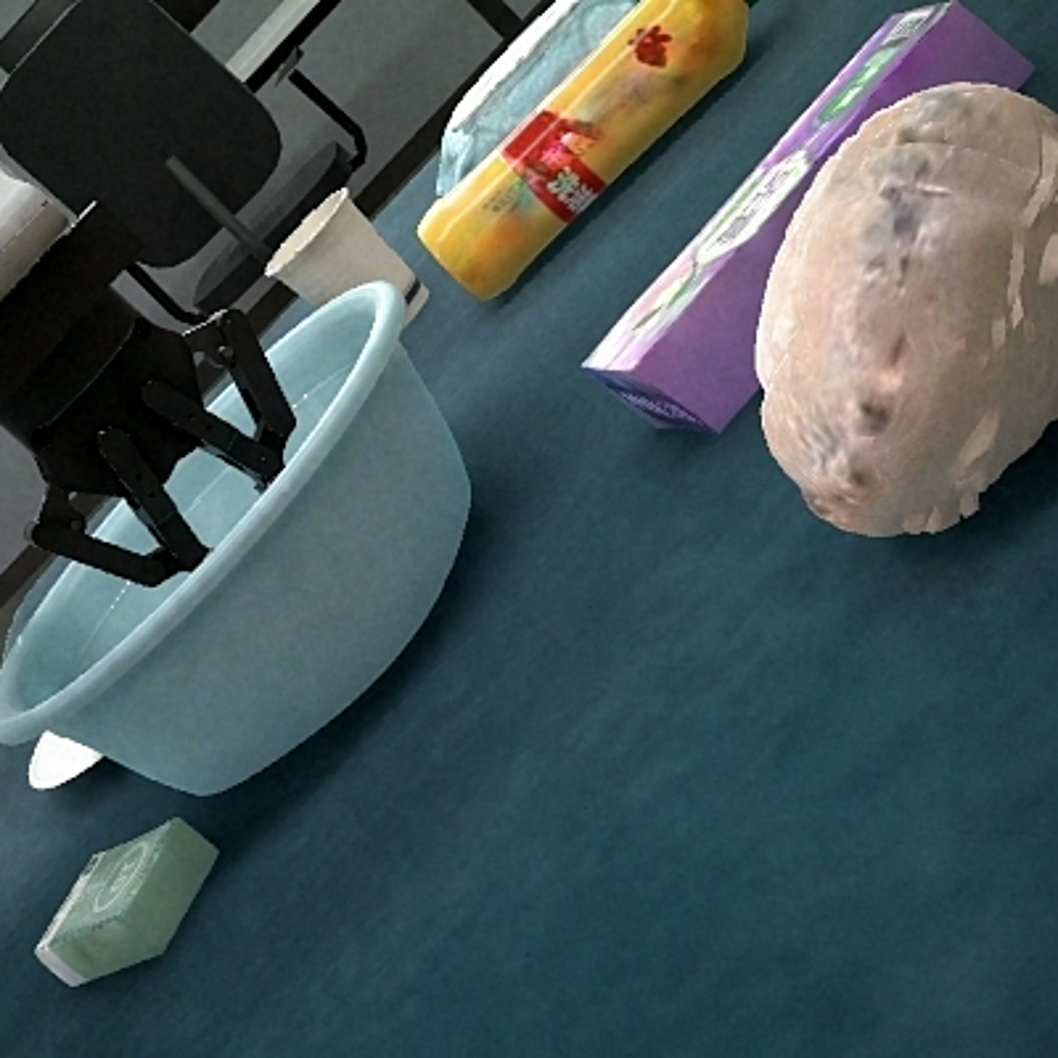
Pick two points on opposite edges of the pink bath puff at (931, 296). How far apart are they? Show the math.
True size ≈ 12.0 cm
Endpoints: (872, 536), (983, 85)
Apparent size = √((983 - 872)² + (536 - 85)²) = 464 px
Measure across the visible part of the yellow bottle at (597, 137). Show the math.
True size ≈ 5.6 cm
Endpoints: (553, 91), (626, 167)
Apparent size = √((626 - 553)² + (167 - 91)²) = 105 px
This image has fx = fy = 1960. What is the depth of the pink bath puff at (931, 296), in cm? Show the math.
Depth = focal length · true size / apparent size = 1960 · 12.0 / 464 = 50.7 cm
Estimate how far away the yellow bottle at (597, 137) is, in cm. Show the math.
Depth = focal length · true size / apparent size = 1960 · 5.6 / 105 = 104.5 cm
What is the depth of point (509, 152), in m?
1.053
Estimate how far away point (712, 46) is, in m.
1.017
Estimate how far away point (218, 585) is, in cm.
74.8
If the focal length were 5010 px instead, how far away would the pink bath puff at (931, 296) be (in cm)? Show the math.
Depth = focal length · true size / apparent size = 5010 · 12.0 / 464 = 129.6 cm
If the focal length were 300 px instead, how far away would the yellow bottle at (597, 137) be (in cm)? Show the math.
Depth = focal length · true size / apparent size = 300 · 5.6 / 105 = 16.0 cm
